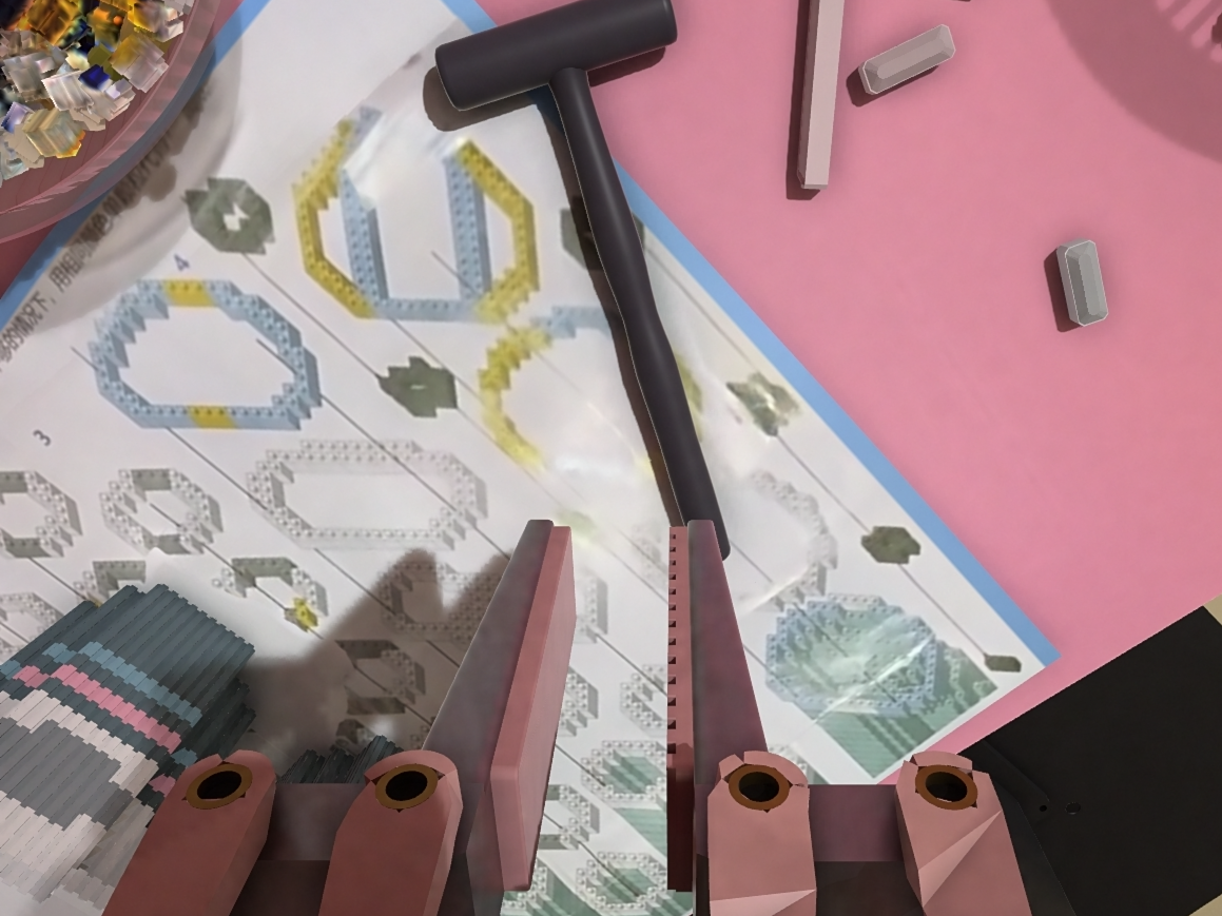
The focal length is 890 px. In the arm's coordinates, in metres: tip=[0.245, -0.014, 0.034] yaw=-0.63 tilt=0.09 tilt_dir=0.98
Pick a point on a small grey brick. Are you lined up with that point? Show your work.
Small grey brick: pixel (1089, 277)
Spot straight below the gripper: (641, 421)
Gap right in the picture ≈ 0.108 m
Gap up in the picture ≈ 0.038 m
Picture right, in the arm's axes = (cos(yaw), sin(yaw)) = (cos(-0.63), sin(-0.63)) = (0.808, -0.589)
Picture up, in the arm's axes = (-sin(yaw), cos(yaw)) = (0.589, 0.808)
Move = gap right × picture right + gap up × picture up = 0.108 × (0.808, -0.589) + 0.038 × (0.589, 0.808) = (0.110, -0.033) m
New position = tip + move = (0.245, -0.014) + (0.110, -0.033) = (0.355, -0.047) m
Distance to move = √(0.110² + (-0.033)²) = 0.115 m
Lined up (within 0.02 m)? 0.115 ≥ 0.02, so no
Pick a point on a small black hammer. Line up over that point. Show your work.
Small black hammer: pixel (489, 55)
Spot straight below the gripper: (641, 421)
Gap right in the picture ≈ -0.031 m
Gap up in the picture ≈ 0.085 m
Picture right, in the arm's axes = (cos(yaw), sin(yaw)) = (cos(-0.63), sin(-0.63)) = (0.808, -0.589)
Picture up, in the arm's axes = (-sin(yaw), cos(yaw)) = (0.589, 0.808)
Move = gap right × picture right + gap up × picture up = -0.031 × (0.808, -0.589) + 0.085 × (0.589, 0.808) = (0.025, 0.087) m
New position = tip + move = (0.245, -0.014) + (0.025, 0.087) = (0.270, 0.073) m
Distance to move = √(0.025² + 0.087²) = 0.091 m
Lined up already (within 0.02 m)? 0.091 ≥ 0.02, so no
